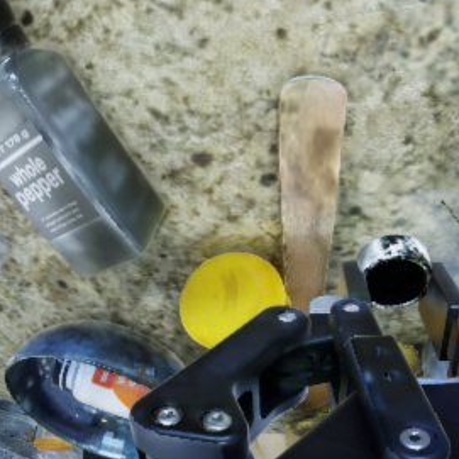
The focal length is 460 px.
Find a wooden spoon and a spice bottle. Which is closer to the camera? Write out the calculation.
Wooden spoon: at (315, 107), depth ~ 23.4 cm
Spice bottle: at (71, 141), depth ~ 21.0 cm
Comparison: 21.0 < 23.4
Closer to the camera: spice bottle
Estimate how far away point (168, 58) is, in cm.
23.0
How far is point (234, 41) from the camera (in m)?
0.224
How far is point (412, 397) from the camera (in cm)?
8.0
